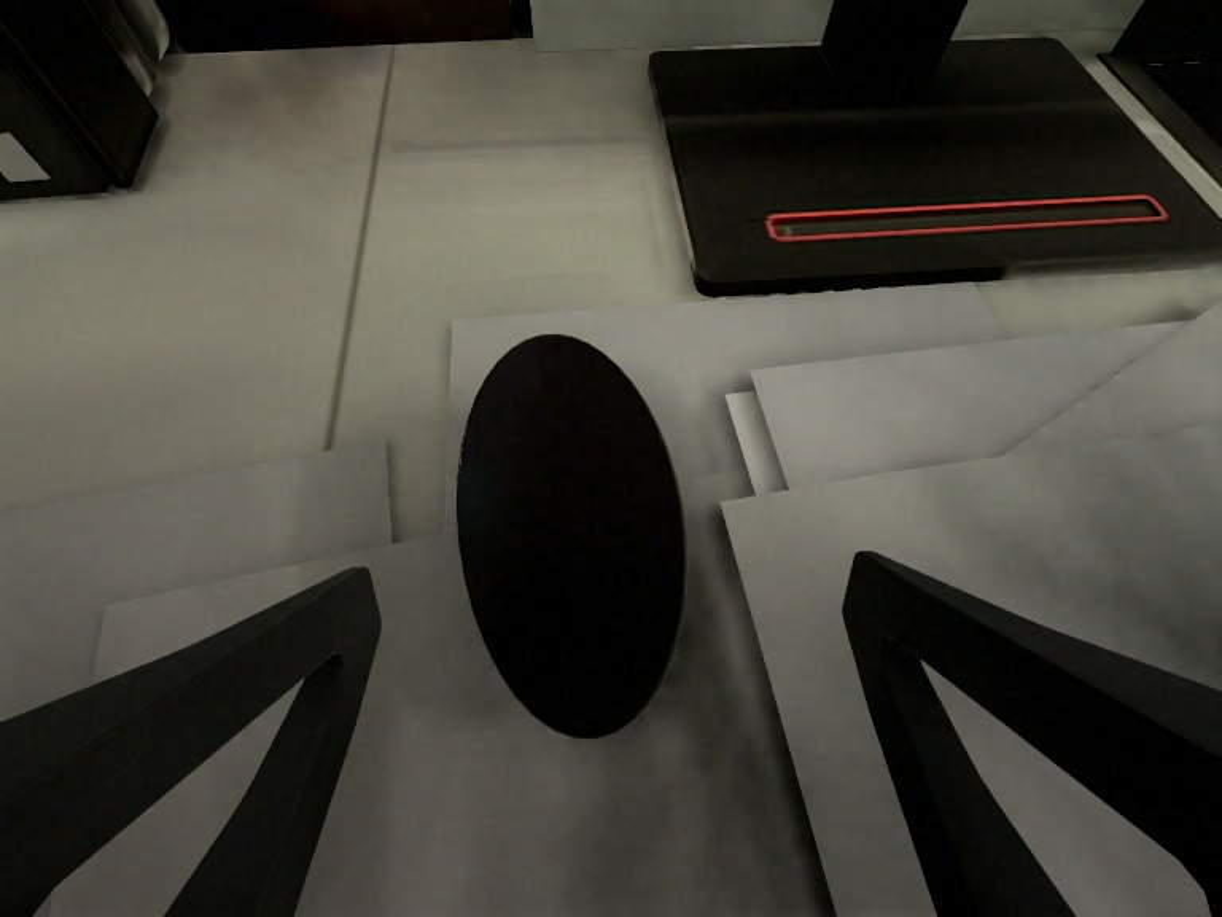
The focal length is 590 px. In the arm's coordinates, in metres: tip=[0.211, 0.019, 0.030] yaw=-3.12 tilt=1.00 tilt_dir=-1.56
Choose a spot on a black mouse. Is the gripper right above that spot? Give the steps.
Black mouse: pixel (579, 443)
Going straight down, the gripper lands at: (609, 639)
Error right in the image ~ -0.008 m
Error up in the image ~ 0.050 m
Image right, in the arm's axes = (cos(yaw), sin(yaw)) = (cos(-3.12), sin(-3.12)) = (-1.000, -0.022)
Image up, in the arm's axes = (-sin(yaw), cos(yaw)) = (0.022, -1.000)
Move = error right * image right + error up * image up = -0.008 * (-1.000, -0.022) + 0.050 * (0.022, -1.000) = (0.009, -0.050) m
Goal = tip + move = (0.211, 0.019) + (0.009, -0.050) = (0.220, -0.031) m
Length of the move = sqrt(0.009**2 + (-0.050)**2) = 0.051 m
Lined up (within 0.02 m)? 0.051 >= 0.02, so no
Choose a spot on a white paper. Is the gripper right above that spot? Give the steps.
White paper: pixel (914, 424)
Going straight down, the gripper lands at: (609, 639)
Error right in the image ~ 0.100 m
Error up in the image ~ 0.073 m
Image right, in the arm's axes = (cos(yaw), sin(yaw)) = (cos(-3.12), sin(-3.12)) = (-1.000, -0.022)
Image up, in the arm's axes = (-sin(yaw), cos(yaw)) = (0.022, -1.000)
Move = error right * image right + error up * image up = 0.100 * (-1.000, -0.022) + 0.073 * (0.022, -1.000) = (-0.098, -0.075) m
Goal = tip + move = (0.211, 0.019) + (-0.098, -0.075) = (0.113, -0.056) m
Length of the move = sqrt((-0.098)**2 + (-0.075)**2) = 0.123 m
Lined up (within 0.02 m)? 0.123 >= 0.02, so no
